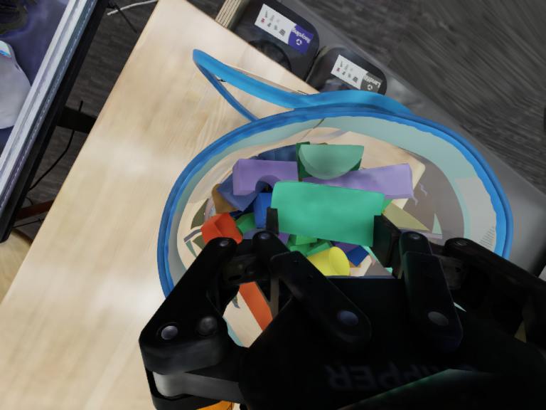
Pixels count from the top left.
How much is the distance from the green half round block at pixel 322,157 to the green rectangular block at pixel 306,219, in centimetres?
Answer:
15.8 centimetres
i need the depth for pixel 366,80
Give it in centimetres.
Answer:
94.6 centimetres
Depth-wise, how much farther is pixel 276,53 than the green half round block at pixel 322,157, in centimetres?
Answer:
62.3 centimetres
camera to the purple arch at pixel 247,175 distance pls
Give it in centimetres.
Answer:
27.6 centimetres
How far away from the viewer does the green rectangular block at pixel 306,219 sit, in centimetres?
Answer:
15.1 centimetres
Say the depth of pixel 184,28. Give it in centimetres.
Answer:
42.2 centimetres
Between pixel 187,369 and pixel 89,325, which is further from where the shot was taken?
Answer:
Pixel 89,325
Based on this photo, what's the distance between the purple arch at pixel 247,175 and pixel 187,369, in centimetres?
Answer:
22.4 centimetres
